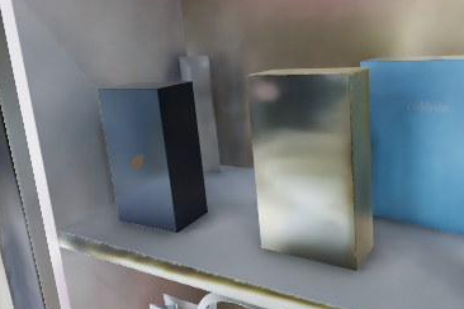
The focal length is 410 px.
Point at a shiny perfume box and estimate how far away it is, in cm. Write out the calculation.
Pixel: (327, 186)
Edge pixels: (307, 68), (312, 260)
Size in the image = sqrt((312 - 307)^2 + (260 - 68)^2) = 192 px
Actual size: about 13.8 cm
Distance = focal length * actual size / size in the image = 410 * 13.8 / 192 = 29.5 cm
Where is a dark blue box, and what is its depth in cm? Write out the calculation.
Pixel: (151, 172)
Edge pixels: (144, 82), (162, 230)
Size in the image = sqrt((162 - 144)^2 + (230 - 82)^2) = 149 px
Actual size: about 13.0 cm
Distance = focal length * actual size / size in the image = 410 * 13.0 / 149 = 35.8 cm
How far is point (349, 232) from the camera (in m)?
0.27
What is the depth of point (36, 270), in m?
0.44
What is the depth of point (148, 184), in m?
0.35
